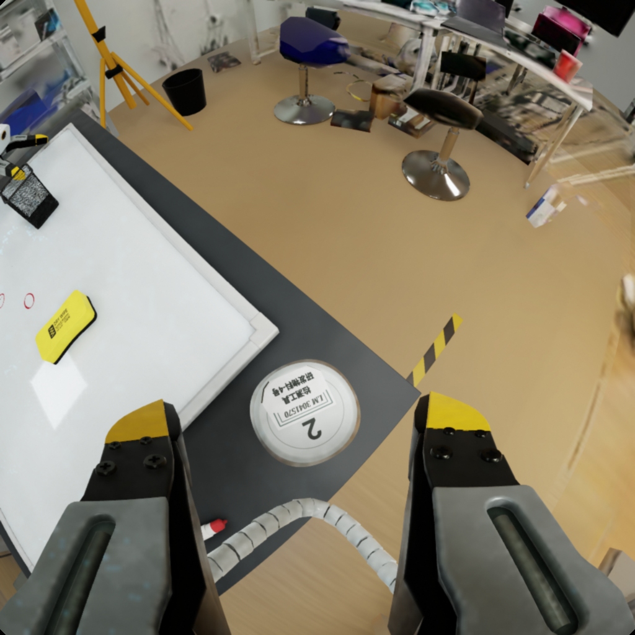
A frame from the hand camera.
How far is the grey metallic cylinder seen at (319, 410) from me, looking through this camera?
Roughly 133 mm.
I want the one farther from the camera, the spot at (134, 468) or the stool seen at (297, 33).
Looks like the stool seen at (297, 33).
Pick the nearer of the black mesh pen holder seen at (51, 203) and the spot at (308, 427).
That would be the spot at (308, 427).
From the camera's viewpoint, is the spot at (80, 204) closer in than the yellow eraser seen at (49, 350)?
no
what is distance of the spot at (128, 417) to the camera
It's 84 mm away.
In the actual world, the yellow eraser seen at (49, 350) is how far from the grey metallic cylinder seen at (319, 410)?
They're about 415 mm apart.
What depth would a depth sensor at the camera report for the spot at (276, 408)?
132 mm from the camera.
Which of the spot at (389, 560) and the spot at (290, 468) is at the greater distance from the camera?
The spot at (290, 468) lies farther out.
